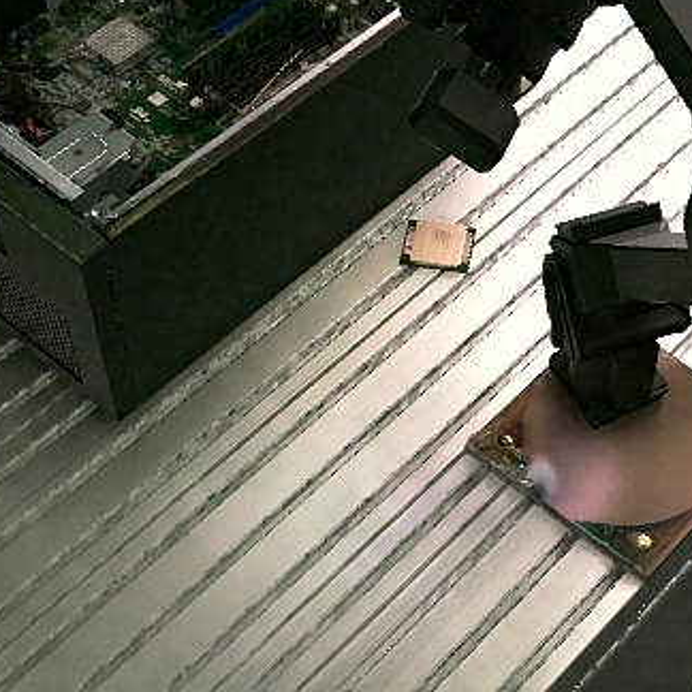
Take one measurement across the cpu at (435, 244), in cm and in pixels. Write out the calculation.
Real size ≈ 5.2 cm
Edge pixels: (404, 241), (471, 249)
Size in the image = √((471 - 404)² + (249 - 241)²) = 67 px
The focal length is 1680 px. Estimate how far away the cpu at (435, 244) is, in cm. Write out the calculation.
Depth = focal length × real size / size in the image = 1680 × 5.2 / 67 = 130.4 cm
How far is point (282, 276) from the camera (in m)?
1.23
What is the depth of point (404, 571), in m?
1.11
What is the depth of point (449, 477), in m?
1.16
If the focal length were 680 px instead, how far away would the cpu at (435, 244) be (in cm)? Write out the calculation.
Depth = focal length × real size / size in the image = 680 × 5.2 / 67 = 52.8 cm
